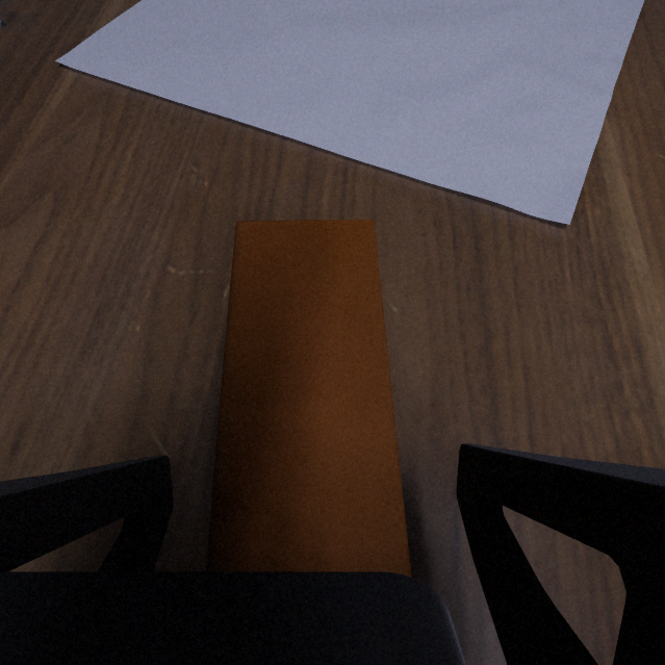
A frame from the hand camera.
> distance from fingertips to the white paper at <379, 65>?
9.4 inches from the fingertips.
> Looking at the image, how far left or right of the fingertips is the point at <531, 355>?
From here, 3.0 inches to the right.
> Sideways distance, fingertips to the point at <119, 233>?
It's 3.3 inches to the left.
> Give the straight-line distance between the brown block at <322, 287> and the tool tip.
About 1.8 inches.
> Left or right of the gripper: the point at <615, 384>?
Right, I think.
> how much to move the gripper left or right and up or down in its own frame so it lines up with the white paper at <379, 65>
Move the gripper 1.2 inches to the right and 5.7 inches up.
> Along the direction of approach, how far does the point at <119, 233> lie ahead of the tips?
I'd say 4.1 inches.
